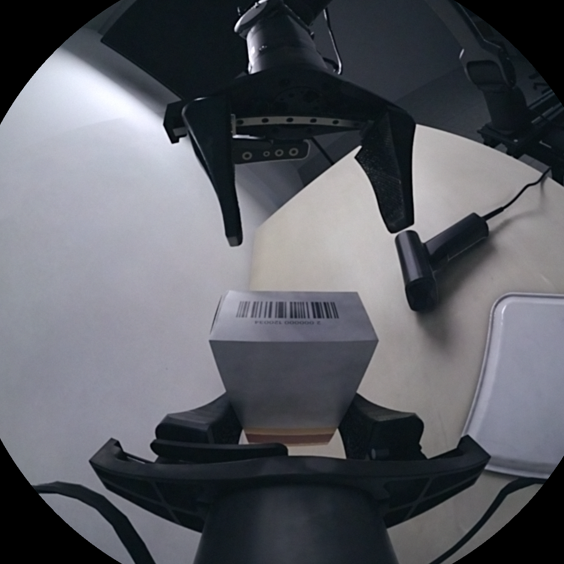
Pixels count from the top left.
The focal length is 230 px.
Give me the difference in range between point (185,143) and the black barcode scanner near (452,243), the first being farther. 558 millimeters
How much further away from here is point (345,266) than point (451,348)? 207 millimeters
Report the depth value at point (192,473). 46 millimeters
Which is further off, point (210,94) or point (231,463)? Point (210,94)
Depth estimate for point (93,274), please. 279 millimeters
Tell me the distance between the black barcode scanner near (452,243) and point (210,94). 300 millimeters
